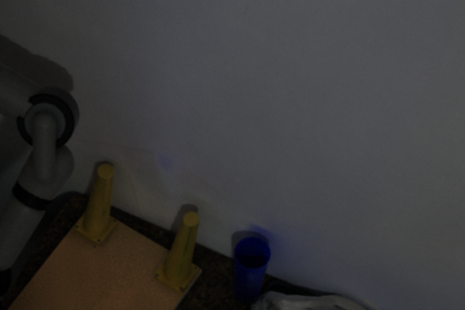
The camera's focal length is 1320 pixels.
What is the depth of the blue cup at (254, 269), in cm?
240.0
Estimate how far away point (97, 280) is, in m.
2.415
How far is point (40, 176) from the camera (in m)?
2.017
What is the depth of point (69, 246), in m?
2.442
